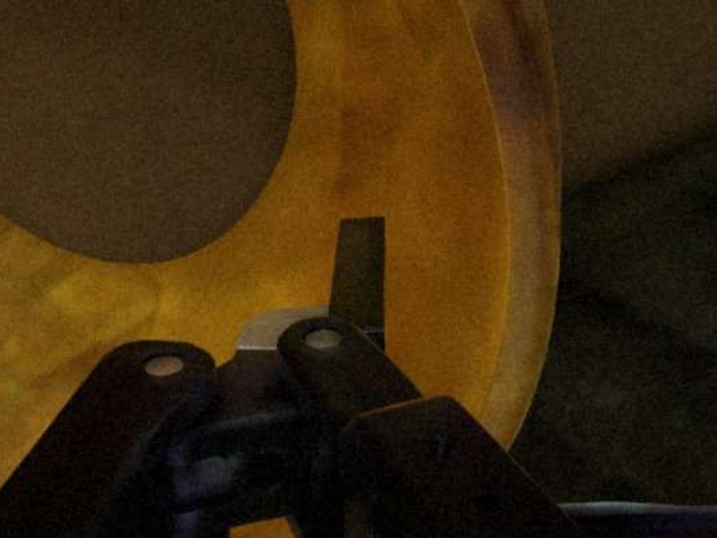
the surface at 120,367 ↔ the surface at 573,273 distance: 20.0 cm
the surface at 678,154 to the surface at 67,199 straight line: 18.6 cm
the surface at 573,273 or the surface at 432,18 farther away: the surface at 573,273
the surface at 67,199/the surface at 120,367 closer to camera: the surface at 120,367
